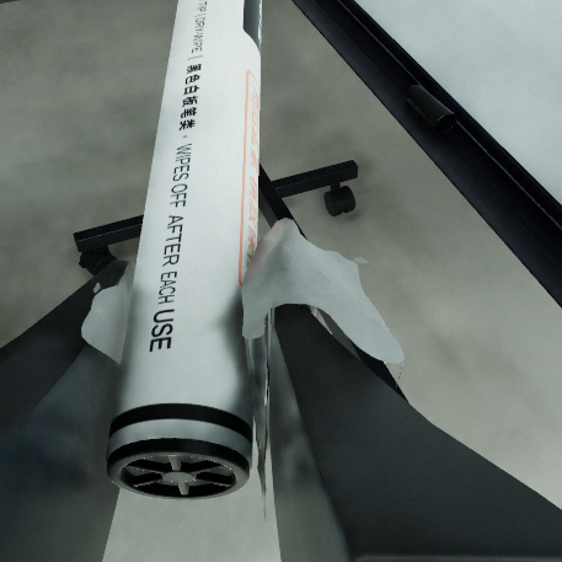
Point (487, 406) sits one hundred three centimetres from the camera.
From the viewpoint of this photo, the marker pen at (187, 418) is seven centimetres away.
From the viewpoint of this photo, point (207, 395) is seven centimetres away.
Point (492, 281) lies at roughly one hundred twenty centimetres from the camera.
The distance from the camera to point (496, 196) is thirty-six centimetres.
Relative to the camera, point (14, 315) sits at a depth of one hundred seventeen centimetres.
